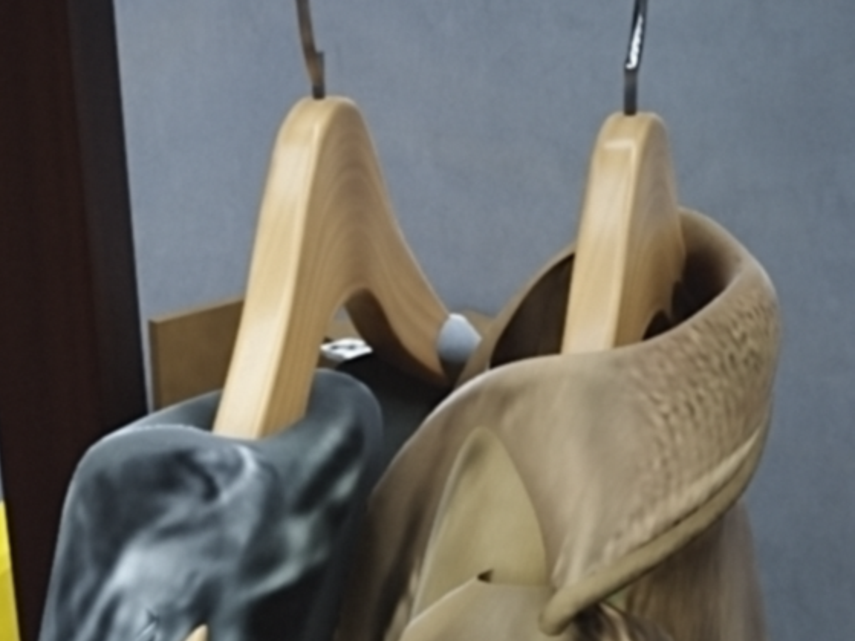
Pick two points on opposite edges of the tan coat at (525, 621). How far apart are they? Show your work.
Real size ~ 12.1 cm
Edges: (335, 630), (764, 611)
Apparent size = sqrt((764 - 335)**2 + (630 - 611)**2) = 429 px
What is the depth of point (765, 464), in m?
1.975
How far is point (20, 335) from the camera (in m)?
0.478
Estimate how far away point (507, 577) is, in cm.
36.7
